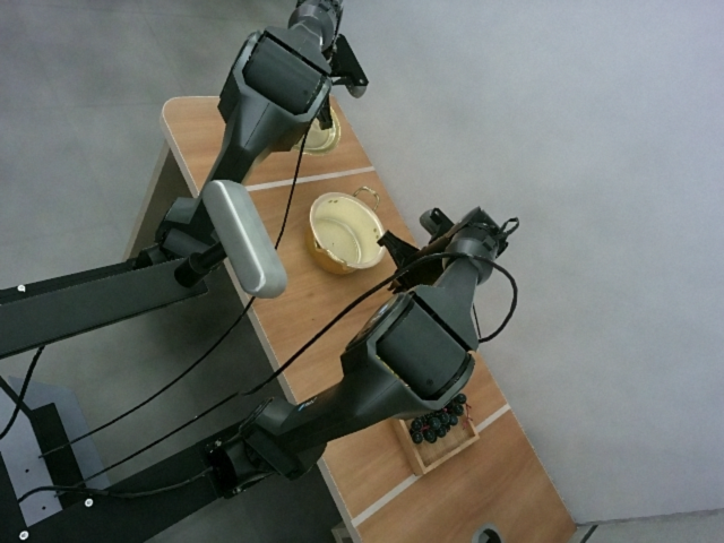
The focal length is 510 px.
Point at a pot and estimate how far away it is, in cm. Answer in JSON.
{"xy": [334, 236], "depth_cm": 103.1}
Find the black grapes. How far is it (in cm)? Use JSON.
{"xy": [422, 429], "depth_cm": 88.7}
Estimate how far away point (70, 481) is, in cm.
101.0
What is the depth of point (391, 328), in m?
0.438
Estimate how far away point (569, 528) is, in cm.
100.8
